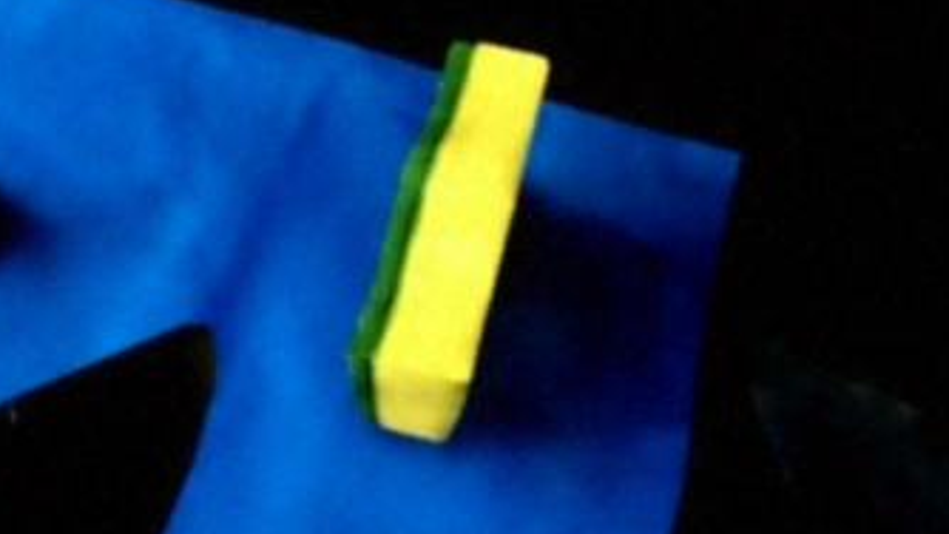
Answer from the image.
How long is a straight line from the fingertips to the yellow green sponge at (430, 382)? Answer in a sentence. The yellow green sponge is located 0.050 m from the end effector's fingertips.
Does the spot at (288, 115) lie left or right of the jaws? Answer in a sentence. Measured against the claw, the spot at (288, 115) lies left.
My hand camera: how far up or down to the spot at (288, 115) from my aim? Answer in a sentence. Aligning the fingers with the spot at (288, 115), as seen in the wrist camera, takes a vertical move of 0.010 m up.
